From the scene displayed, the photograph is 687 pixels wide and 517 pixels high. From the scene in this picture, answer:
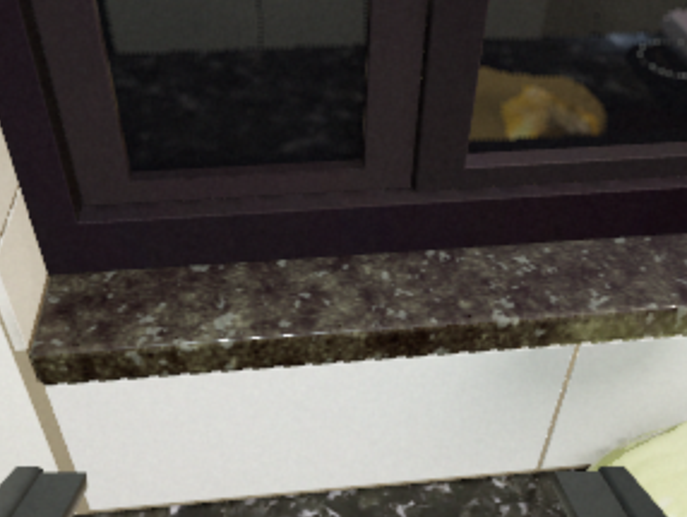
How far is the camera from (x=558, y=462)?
446mm

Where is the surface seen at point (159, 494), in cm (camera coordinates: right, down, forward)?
(-10.5, 13.5, 41.7)

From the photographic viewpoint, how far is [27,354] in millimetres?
340

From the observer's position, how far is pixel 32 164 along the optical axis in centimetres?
33.9

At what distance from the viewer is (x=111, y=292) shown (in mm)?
370

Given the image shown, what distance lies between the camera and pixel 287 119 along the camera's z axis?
1.197 ft

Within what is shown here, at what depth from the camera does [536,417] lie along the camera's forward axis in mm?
415

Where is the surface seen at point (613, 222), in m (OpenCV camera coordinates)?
(0.144, -0.018, 0.404)

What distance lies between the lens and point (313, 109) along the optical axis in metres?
0.36

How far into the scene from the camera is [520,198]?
15.21 inches

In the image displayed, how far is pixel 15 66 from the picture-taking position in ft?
1.02

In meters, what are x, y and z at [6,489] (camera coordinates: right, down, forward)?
(-0.053, 0.037, 0.116)
